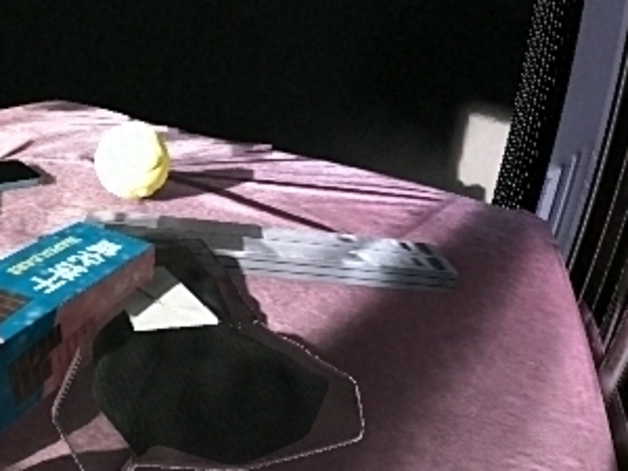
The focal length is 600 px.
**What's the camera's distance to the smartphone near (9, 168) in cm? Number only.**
53.1

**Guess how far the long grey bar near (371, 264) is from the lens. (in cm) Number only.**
44.4

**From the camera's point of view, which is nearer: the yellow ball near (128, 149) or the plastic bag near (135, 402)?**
plastic bag

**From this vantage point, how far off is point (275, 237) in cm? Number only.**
45.7

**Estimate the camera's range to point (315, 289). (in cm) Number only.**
42.8

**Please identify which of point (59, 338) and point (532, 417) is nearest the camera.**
point (59, 338)

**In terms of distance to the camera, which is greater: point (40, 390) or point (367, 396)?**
point (367, 396)

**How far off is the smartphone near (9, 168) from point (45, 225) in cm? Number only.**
13.3

